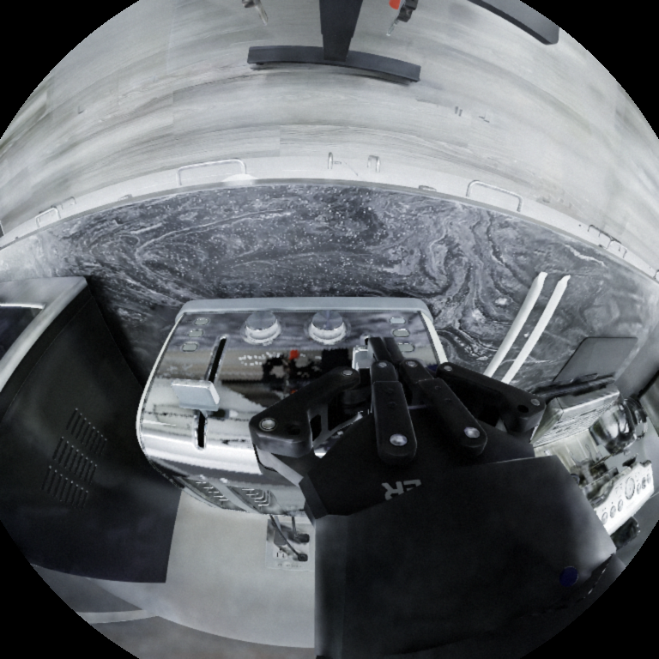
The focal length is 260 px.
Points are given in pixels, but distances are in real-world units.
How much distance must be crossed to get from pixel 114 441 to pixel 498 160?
4.869ft

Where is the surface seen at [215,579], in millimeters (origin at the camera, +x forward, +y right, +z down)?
(339, -243, 535)

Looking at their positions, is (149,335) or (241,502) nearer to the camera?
(241,502)

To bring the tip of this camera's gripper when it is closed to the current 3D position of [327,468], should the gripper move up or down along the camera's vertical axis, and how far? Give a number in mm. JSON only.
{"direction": "down", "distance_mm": 28}

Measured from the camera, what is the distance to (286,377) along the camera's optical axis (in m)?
0.19

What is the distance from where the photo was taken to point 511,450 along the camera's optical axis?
0.07m

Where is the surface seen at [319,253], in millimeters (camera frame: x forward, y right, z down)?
(239, -9, -71)

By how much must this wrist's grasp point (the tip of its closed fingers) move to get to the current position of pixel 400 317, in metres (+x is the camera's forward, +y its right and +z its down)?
(0.065, 0.032, -0.025)

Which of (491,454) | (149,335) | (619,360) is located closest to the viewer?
(491,454)

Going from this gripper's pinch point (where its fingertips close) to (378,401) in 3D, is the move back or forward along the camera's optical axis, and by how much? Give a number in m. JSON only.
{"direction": "back", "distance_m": 0.081}

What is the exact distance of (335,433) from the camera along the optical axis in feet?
0.54

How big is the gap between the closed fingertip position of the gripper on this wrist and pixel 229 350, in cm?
12.2

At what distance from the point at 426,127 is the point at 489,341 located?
939mm

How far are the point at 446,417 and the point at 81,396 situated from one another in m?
0.36

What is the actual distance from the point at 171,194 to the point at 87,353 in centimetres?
21.4

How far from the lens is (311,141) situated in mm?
822

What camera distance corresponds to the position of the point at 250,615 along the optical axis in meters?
0.28

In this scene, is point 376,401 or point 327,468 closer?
point 327,468

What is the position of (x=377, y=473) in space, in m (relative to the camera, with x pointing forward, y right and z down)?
(0.068, 0.014, 0.042)

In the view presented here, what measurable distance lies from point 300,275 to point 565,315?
0.39m

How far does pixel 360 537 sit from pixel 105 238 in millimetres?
345

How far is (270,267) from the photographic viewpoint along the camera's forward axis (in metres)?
0.25

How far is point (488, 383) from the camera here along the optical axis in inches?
4.13

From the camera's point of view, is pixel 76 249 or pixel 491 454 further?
pixel 76 249

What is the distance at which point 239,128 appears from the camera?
767 millimetres

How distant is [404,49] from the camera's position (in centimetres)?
54.5

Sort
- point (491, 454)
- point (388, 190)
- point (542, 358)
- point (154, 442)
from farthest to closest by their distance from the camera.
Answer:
1. point (542, 358)
2. point (388, 190)
3. point (154, 442)
4. point (491, 454)
